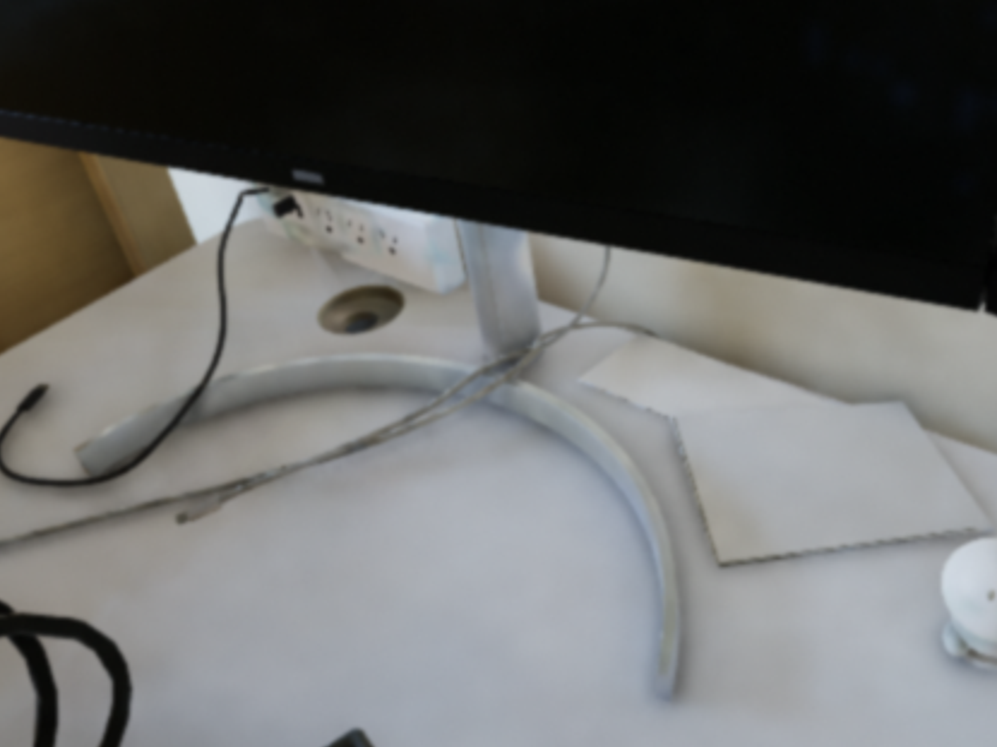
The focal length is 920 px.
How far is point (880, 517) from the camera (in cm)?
49.2
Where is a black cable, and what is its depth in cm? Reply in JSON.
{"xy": [39, 392], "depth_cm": 65.8}
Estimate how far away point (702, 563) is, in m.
0.485
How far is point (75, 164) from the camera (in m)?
0.807
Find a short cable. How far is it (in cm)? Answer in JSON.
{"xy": [205, 510], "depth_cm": 54.9}
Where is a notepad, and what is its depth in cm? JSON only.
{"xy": [801, 483], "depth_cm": 51.6}
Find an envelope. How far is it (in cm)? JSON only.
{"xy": [688, 385], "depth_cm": 59.8}
